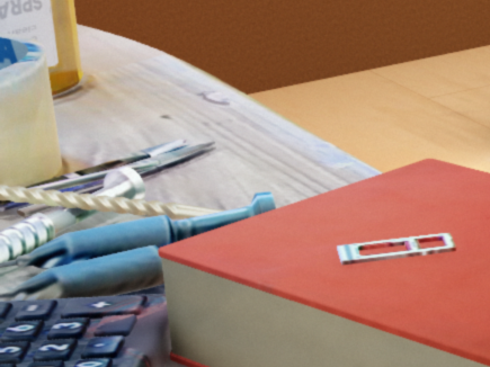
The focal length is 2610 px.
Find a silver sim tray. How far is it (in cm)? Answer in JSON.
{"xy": [348, 253], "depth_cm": 81.1}
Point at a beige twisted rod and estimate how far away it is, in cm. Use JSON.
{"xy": [12, 193], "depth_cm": 96.6}
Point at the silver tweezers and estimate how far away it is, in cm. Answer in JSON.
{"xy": [166, 161], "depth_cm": 104.4}
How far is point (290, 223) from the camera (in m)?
0.848
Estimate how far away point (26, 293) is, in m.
0.888
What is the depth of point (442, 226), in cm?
83.5
